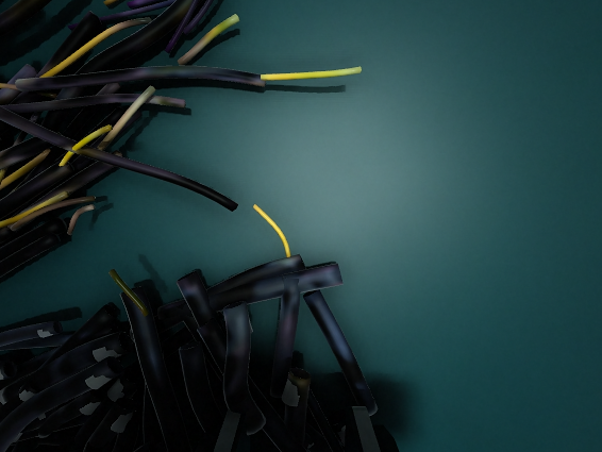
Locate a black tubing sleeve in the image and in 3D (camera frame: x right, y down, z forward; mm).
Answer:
[312, 297], at (4, 28, 109)

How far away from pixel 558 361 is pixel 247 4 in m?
0.189

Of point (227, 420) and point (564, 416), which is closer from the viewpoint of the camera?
point (227, 420)

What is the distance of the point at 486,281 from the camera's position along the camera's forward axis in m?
0.113

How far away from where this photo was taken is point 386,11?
0.095m

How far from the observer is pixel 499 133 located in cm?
10.3

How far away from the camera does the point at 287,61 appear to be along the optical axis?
98 millimetres

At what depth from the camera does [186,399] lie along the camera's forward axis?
122 mm

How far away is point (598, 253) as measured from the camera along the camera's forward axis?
111mm

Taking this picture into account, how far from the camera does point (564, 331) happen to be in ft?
0.384

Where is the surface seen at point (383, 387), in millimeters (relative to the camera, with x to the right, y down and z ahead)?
(35, 69, 121)

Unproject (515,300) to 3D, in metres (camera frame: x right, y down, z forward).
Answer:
(0.088, 0.030, 0.115)

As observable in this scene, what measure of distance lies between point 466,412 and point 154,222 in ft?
0.507

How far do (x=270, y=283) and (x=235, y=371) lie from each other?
0.032 metres

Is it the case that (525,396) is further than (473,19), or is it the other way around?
(525,396)

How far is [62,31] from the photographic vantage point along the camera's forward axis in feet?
0.315

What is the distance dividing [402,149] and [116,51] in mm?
105
